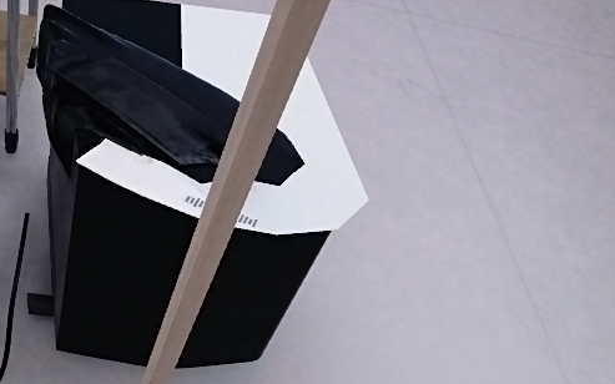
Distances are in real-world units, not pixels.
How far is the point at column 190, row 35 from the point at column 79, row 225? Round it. 37 cm
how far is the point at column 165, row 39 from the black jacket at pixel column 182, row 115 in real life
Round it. 22 cm
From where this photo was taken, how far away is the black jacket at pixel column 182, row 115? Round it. 87 cm
